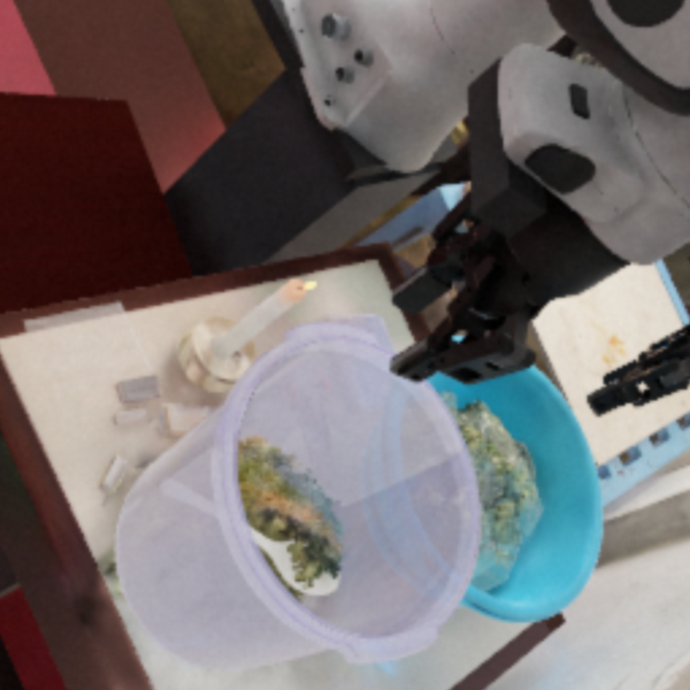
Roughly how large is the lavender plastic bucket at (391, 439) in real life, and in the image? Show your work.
Actual span ≈ 24.4 cm
Edges: (184, 662), (443, 403)
Span in pixels = sqrt((443 - 184)^2 + (662 - 403)^2) = 366 px
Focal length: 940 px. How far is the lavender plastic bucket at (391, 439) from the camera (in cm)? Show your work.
Distance from the camera = focal length * actual span / span in pixels = 940 * 24.4 / 366 = 62.7 cm
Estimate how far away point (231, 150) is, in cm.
102.8
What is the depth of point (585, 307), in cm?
138.4
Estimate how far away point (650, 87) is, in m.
0.40
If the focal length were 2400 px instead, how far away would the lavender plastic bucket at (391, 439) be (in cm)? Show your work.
Distance from the camera = focal length * actual span / span in pixels = 2400 * 24.4 / 366 = 160.0 cm
